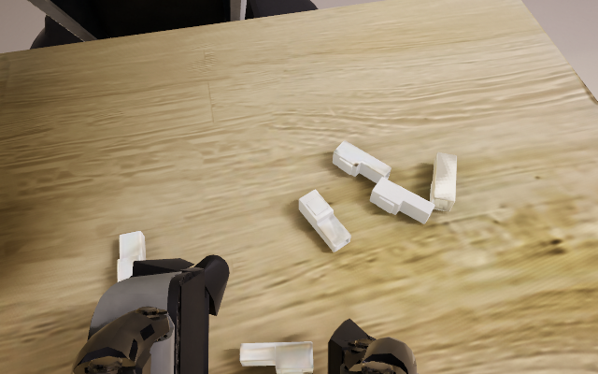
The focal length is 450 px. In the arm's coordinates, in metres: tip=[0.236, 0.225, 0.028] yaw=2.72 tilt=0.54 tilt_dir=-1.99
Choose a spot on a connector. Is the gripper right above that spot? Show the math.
Connector: at (444, 178)
Where the gripper would land: (278, 348)
Gap right in the image ≈ 0.071 m
Gap up in the image ≈ 0.071 m
Image right, in the arm's axes = (cos(yaw), sin(yaw)) = (cos(2.72), sin(2.72)) = (-0.912, 0.409)
Image up, in the arm's axes = (-sin(yaw), cos(yaw)) = (-0.409, -0.912)
Move = gap right · image right + gap up · image up = 0.071 · (-0.912, 0.409) + 0.071 · (-0.409, -0.912) = (-0.094, -0.036) m
New position = tip + move = (0.236, 0.225) + (-0.094, -0.036) = (0.142, 0.189) m
Length of the move = √((-0.094)² + (-0.036)²) = 0.101 m
Lined up (within 0.02 m)? 0.101 ≥ 0.02, so no
